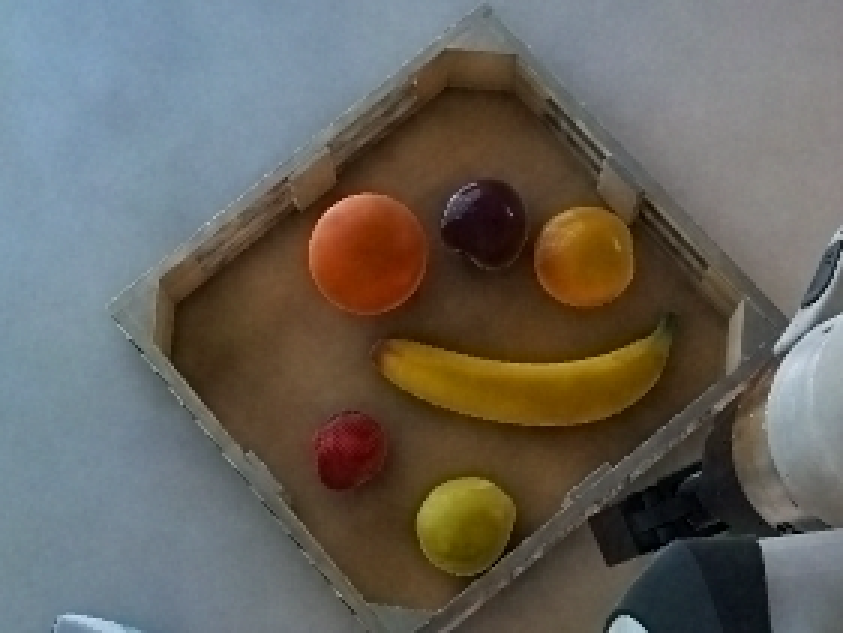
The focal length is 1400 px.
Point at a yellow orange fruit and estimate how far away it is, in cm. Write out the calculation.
Location: (580, 250)
Endpoints: (534, 256), (632, 256)
Span in the image = 632 - 534 = 98 px
True span ≈ 5.7 cm
Depth = focal length × true span / span in the image = 1400 × 5.7 / 98 = 81.4 cm
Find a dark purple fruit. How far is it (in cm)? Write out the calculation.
Location: (481, 235)
Endpoints: (447, 201), (524, 240)
Span in the image = √((524 - 447)² + (240 - 201)²) = 86 px
True span ≈ 5.3 cm
Depth = focal length × true span / span in the image = 1400 × 5.3 / 86 = 86.3 cm
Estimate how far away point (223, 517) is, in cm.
87.9
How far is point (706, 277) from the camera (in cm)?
84.2
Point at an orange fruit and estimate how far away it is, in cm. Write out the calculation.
Location: (388, 238)
Endpoints: (367, 195), (367, 315)
Span in the image = 315 - 195 = 120 px
True span ≈ 7.0 cm
Depth = focal length × true span / span in the image = 1400 × 7.0 / 120 = 81.7 cm
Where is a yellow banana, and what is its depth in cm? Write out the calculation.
Location: (409, 361)
Endpoints: (405, 389), (665, 362)
Span in the image = √((665 - 405)² + (389 - 362)²) = 261 px
True span ≈ 15.4 cm
Depth = focal length × true span / span in the image = 1400 × 15.4 / 261 = 82.6 cm
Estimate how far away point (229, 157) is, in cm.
91.9
